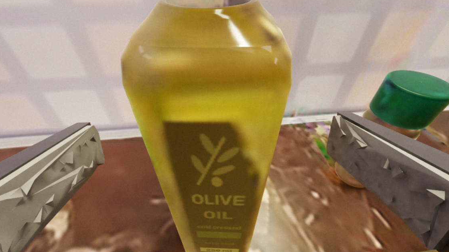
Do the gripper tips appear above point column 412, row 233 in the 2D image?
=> Yes.
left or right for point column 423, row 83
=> I'd say right.
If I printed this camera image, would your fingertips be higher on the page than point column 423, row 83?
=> No.
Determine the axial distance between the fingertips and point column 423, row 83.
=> 6 cm in the pointing direction.
